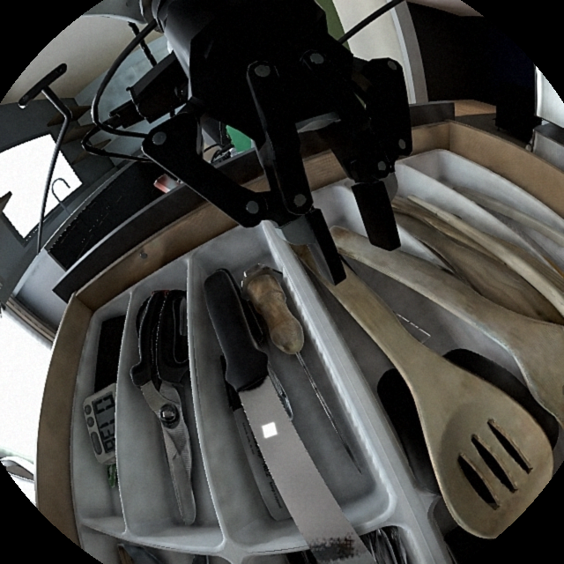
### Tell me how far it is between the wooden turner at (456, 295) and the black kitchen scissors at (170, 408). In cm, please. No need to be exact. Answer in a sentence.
The Euclidean distance from the wooden turner at (456, 295) to the black kitchen scissors at (170, 408) measures 23 centimetres.

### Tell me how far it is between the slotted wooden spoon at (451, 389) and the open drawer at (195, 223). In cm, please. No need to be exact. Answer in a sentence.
The Euclidean distance from the slotted wooden spoon at (451, 389) to the open drawer at (195, 223) measures 26 centimetres.

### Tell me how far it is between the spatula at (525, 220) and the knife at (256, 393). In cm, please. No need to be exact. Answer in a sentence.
The Euclidean distance from the spatula at (525, 220) to the knife at (256, 393) measures 30 centimetres.

